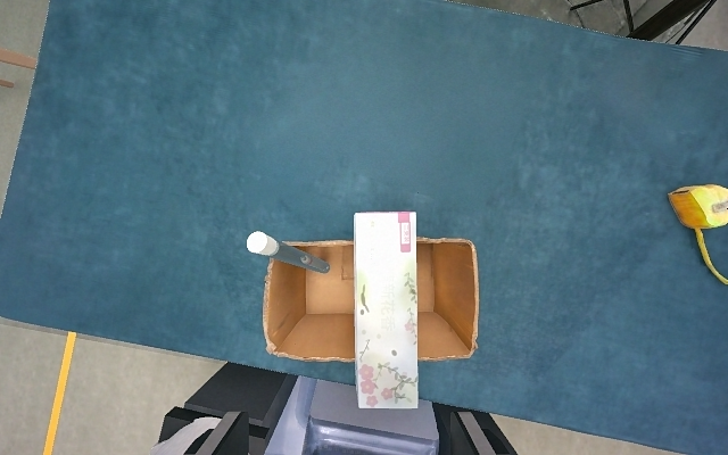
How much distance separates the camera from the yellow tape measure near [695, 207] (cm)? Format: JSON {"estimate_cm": 41.9}
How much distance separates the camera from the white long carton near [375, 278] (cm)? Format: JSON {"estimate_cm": 24.0}
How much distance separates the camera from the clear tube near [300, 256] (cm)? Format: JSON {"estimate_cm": 30.3}
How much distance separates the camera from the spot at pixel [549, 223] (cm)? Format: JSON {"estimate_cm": 44.5}
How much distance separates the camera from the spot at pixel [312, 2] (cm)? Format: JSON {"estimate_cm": 45.1}
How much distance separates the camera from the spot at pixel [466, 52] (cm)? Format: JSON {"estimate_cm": 45.1}
